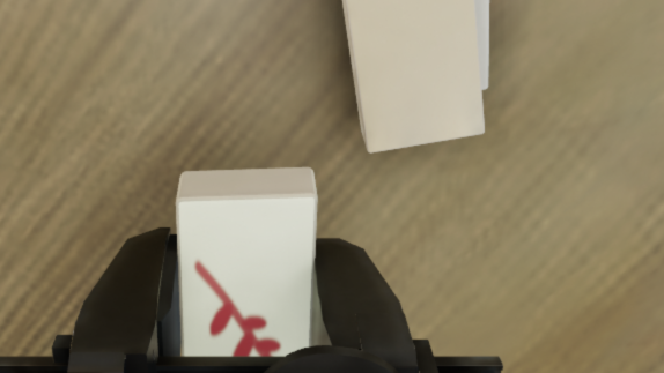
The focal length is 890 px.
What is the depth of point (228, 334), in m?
0.201
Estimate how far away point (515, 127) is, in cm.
24.9
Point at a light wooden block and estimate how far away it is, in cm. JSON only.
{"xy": [433, 81], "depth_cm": 21.2}
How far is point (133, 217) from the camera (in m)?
0.261
